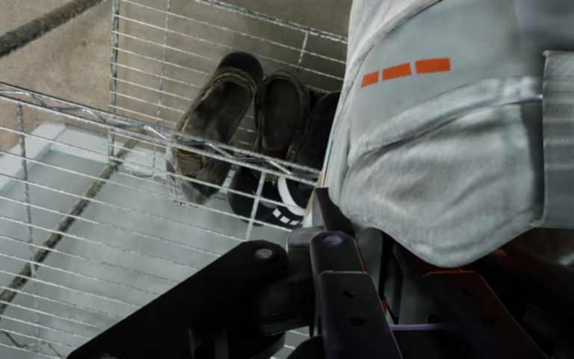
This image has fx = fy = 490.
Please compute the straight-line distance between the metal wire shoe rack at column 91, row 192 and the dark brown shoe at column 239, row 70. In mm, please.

My estimate is 380 mm.

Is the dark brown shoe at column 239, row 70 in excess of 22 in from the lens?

yes

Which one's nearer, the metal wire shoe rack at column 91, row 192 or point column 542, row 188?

Point column 542, row 188 is the nearer one.

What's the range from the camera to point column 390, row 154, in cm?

11.9 cm, roughly.

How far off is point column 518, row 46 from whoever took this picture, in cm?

Around 10.1 cm.

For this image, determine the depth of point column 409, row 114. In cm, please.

I'd estimate 11.4 cm.

